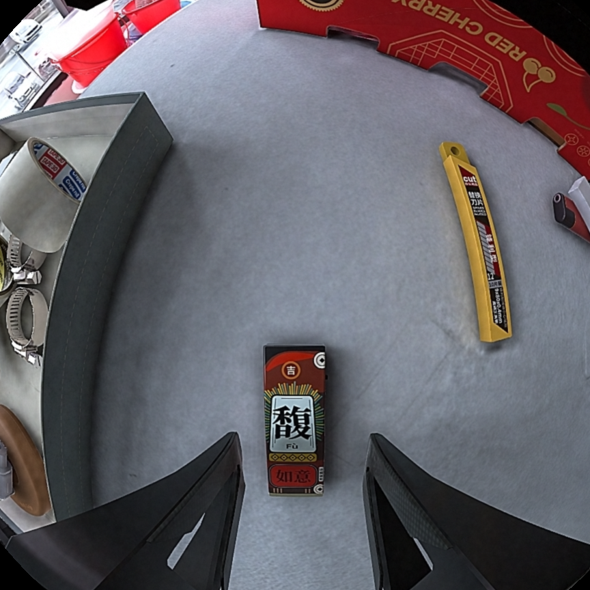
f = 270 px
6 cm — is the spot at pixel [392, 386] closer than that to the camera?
No.
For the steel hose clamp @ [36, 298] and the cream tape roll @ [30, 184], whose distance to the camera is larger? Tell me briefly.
Farther: the steel hose clamp
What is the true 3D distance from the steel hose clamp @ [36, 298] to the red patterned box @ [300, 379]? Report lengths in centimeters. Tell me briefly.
Best guess: 15.0 cm.
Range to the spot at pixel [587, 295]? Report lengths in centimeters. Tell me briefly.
10.9 cm from the camera.
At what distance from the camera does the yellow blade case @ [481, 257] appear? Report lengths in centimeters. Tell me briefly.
That's 10.5 cm.
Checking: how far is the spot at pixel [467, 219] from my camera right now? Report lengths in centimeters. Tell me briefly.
About 10.9 cm from the camera.
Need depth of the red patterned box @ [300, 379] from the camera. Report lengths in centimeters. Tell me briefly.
Estimated at 10.0 cm.
